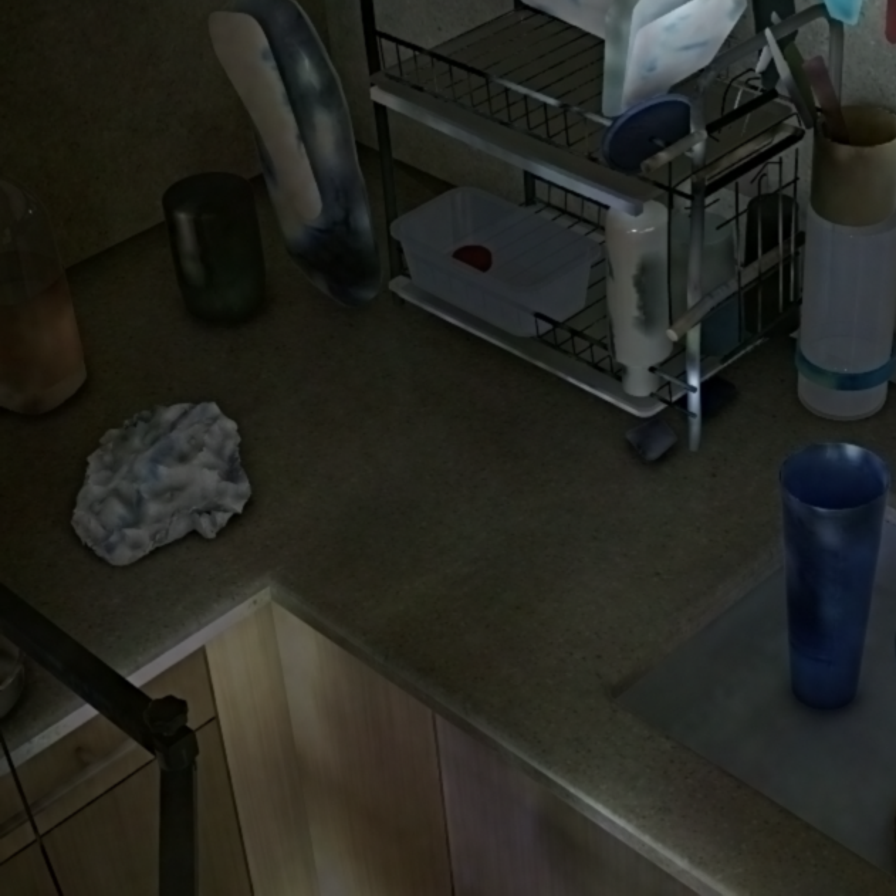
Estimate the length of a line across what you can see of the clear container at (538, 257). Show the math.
Real size ≈ 22.8 cm
Edge pixels: (398, 217), (584, 301)
Size in pixels = sqrt((584 - 398)^2 + (301 - 217)^2) = 204 px
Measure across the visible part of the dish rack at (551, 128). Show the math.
Real size ≈ 49.3 cm
Edge pixels: (368, 64), (793, 272)
Size in pixels = sqrt((793 - 368)^2 + (272 - 64)^2) = 473 px
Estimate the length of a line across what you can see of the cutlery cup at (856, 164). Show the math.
Real size ≈ 11.9 cm
Edge pixels: (852, 226), (860, 105)
Size in pixels = sqrt((860 - 852)^2 + (226 - 105)^2) = 121 px
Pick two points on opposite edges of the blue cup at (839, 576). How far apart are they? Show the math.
Real size ≈ 7.9 cm
Edge pixels: (785, 576), (876, 576)
Size in pixels = 876 - 785 = 91 px
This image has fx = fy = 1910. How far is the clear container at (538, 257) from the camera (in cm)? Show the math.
Depth = focal length * real size / size in pixels = 1910 * 22.8 / 204 = 213.5 cm
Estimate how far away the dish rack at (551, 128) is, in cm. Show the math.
Depth = focal length * real size / size in pixels = 1910 * 49.3 / 473 = 199.1 cm
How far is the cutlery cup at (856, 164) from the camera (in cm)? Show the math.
Depth = focal length * real size / size in pixels = 1910 * 11.9 / 121 = 187.8 cm
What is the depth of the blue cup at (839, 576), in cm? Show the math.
Depth = focal length * real size / size in pixels = 1910 * 7.9 / 91 = 165.8 cm
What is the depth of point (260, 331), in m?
2.10
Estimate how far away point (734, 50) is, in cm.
168.7
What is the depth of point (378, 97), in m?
1.95
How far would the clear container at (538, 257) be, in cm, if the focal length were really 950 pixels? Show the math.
Depth = focal length * real size / size in pixels = 950 * 22.8 / 204 = 106.2 cm
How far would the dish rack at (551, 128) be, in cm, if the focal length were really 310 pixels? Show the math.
Depth = focal length * real size / size in pixels = 310 * 49.3 / 473 = 32.3 cm
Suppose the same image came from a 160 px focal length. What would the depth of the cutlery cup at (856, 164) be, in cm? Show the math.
Depth = focal length * real size / size in pixels = 160 * 11.9 / 121 = 15.7 cm
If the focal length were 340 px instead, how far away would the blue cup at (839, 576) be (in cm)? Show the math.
Depth = focal length * real size / size in pixels = 340 * 7.9 / 91 = 29.5 cm
